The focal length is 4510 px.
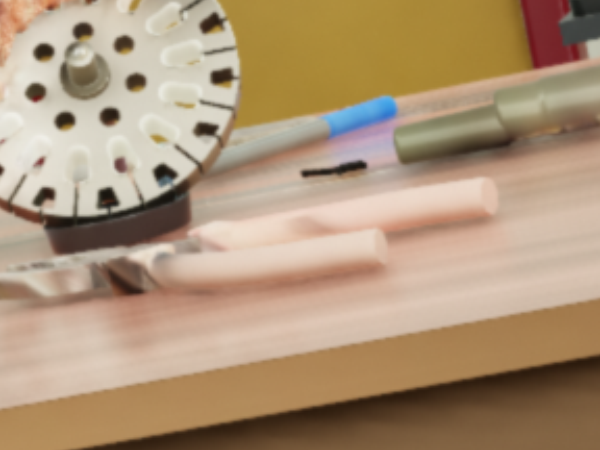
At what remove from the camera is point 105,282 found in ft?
5.574

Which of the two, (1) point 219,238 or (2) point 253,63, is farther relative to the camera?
(2) point 253,63

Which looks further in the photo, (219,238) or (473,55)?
(473,55)

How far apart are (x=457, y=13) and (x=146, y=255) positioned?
1.105m

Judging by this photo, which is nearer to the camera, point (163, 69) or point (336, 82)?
point (163, 69)

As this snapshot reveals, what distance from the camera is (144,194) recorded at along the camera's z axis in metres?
1.843

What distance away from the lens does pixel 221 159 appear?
78.34 inches

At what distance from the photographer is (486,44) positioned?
2756 mm

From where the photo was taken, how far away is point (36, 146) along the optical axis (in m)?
1.860

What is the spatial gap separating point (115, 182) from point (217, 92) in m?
0.057

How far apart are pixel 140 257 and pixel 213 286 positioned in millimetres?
48

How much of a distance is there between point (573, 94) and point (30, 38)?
0.749ft

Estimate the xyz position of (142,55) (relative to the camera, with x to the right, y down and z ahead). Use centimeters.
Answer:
(-6.5, -7.1, 187.1)

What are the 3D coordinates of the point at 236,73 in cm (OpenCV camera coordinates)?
(-2.6, -6.2, 186.4)

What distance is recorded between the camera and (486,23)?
108.51 inches

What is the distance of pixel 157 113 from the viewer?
185.9 cm

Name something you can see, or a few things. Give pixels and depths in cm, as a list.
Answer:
- blue marker pen (269,151): 200.8 cm
- pliers (301,230): 168.9 cm
- slotted disc (3,34): 187.5 cm

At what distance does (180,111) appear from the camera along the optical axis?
73.17 inches
